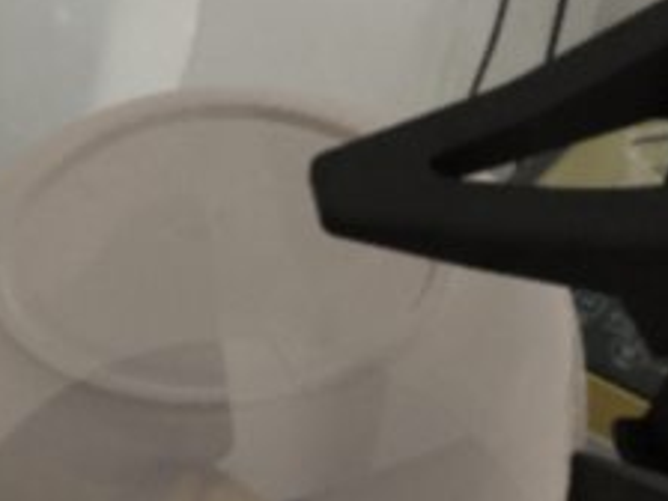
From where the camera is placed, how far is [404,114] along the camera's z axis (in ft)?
3.206

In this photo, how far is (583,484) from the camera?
0.103 m

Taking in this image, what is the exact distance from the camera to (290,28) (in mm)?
730

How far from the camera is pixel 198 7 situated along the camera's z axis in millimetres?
202

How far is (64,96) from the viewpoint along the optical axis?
7.24 inches

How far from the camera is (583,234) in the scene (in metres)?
0.101

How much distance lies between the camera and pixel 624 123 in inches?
5.21
